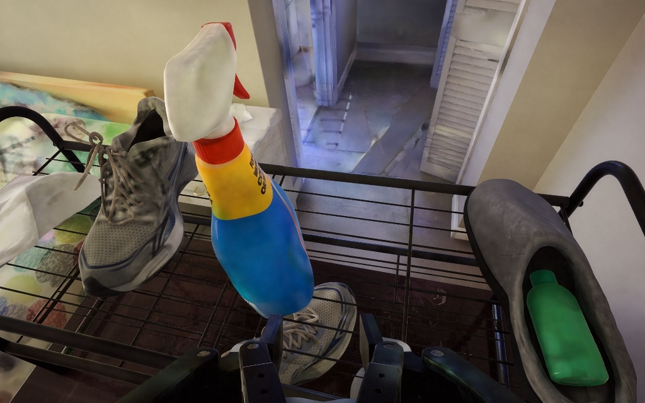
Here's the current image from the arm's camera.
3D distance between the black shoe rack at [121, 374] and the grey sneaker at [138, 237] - 25.4 cm.
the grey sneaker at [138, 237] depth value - 38.3 cm.
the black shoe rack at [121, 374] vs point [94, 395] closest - The black shoe rack at [121, 374].
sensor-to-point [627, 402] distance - 26.1 cm.
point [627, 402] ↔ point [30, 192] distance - 66.2 cm.
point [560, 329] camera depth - 28.8 cm.
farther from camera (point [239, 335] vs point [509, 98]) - Point [509, 98].
